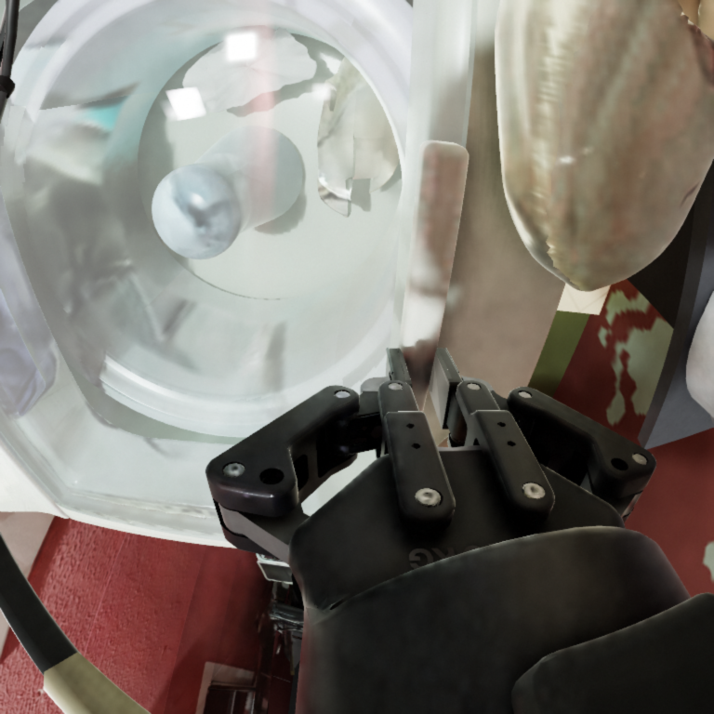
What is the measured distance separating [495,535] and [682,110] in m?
0.127

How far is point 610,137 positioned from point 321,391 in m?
0.122

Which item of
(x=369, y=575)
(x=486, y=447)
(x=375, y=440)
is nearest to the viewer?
(x=369, y=575)

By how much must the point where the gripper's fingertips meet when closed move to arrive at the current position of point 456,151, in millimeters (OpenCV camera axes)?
(6, -73, -67)

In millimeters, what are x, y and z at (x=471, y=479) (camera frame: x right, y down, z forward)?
(29, 31, 88)

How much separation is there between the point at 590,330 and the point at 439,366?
140.9cm

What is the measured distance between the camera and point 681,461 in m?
0.694

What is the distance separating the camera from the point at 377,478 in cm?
8.8

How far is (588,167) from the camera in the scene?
0.086 meters

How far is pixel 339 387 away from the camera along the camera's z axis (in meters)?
0.126

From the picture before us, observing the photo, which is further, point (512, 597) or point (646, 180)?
point (646, 180)

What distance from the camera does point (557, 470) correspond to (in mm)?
110

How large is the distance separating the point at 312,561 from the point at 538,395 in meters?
0.097

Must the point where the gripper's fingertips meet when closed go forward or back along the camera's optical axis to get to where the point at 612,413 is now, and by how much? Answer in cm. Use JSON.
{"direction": "forward", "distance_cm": 89.4}

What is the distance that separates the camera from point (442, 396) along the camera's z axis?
147 millimetres

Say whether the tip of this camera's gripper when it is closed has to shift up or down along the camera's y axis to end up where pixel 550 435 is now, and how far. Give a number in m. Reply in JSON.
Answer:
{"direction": "down", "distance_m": 0.023}

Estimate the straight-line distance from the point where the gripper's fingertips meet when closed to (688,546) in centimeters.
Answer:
103.9

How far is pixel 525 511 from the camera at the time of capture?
0.070 m

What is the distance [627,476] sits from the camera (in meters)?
0.080

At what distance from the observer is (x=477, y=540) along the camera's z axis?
0.069 meters

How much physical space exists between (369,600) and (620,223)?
0.126 metres

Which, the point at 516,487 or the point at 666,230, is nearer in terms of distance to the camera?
the point at 516,487

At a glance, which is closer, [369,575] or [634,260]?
[369,575]

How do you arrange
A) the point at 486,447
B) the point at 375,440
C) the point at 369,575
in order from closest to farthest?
the point at 369,575
the point at 486,447
the point at 375,440

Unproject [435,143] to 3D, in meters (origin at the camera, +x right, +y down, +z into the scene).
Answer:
(0.026, -0.071, 0.107)

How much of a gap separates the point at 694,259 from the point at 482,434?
5.95 inches

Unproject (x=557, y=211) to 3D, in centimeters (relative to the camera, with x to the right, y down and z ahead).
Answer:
(6.5, -4.7, 10.2)
